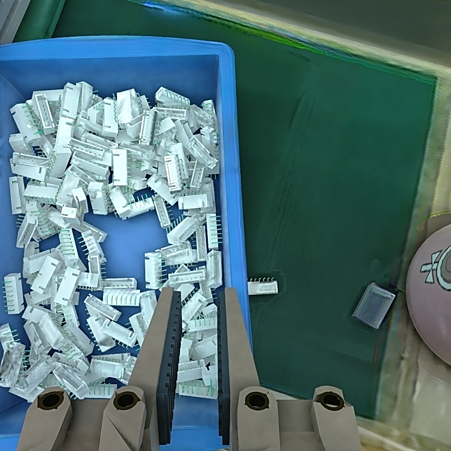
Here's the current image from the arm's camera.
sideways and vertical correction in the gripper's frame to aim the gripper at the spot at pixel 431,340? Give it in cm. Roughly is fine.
To center the spot at pixel 431,340 on the tool axis, the gripper moves 12 centimeters right and 5 centimeters down.
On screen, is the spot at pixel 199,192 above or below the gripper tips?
The spot at pixel 199,192 appears above the gripper tips in the picture.
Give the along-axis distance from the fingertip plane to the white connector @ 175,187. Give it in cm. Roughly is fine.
7 centimeters more.
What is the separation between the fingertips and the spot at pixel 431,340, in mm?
Something like 140 millimeters.
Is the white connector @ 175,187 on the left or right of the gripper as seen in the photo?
I'd say left.
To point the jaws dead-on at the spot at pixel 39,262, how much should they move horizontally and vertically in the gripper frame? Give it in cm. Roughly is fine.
The in-plane displacement from the gripper axis to the spot at pixel 39,262 amounts to 9 centimeters left and 1 centimeter down.
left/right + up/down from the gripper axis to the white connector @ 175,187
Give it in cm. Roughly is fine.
It's 1 centimeter to the left and 3 centimeters up.
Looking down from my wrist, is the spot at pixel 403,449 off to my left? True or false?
false
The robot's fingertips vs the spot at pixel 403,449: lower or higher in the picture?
In the picture, the robot's fingertips appear higher than the spot at pixel 403,449.
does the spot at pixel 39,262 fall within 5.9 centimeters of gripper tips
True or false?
false
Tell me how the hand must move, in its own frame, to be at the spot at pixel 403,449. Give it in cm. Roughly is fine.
In the tool frame, the offset from the fingertips to the spot at pixel 403,449 is 11 centimeters right, 11 centimeters down and 3 centimeters forward.
